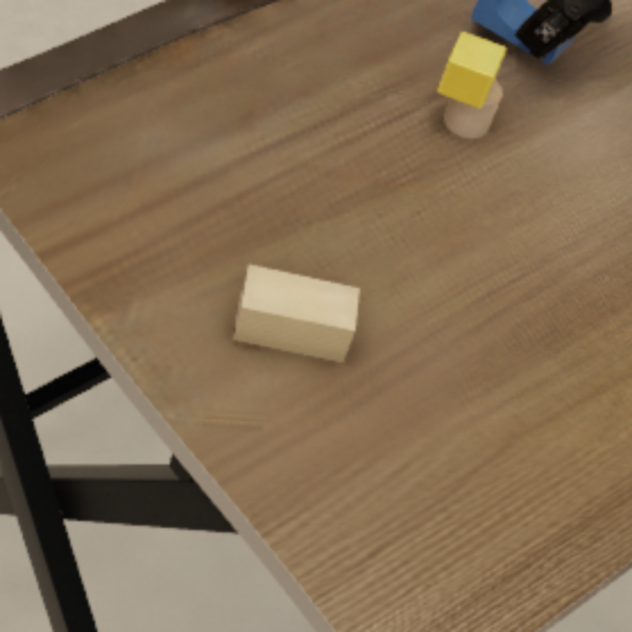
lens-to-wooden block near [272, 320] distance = 77.6 centimetres.
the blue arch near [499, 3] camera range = 95.7 centimetres.
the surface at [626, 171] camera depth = 93.1 centimetres.
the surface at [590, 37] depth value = 100.2 centimetres.
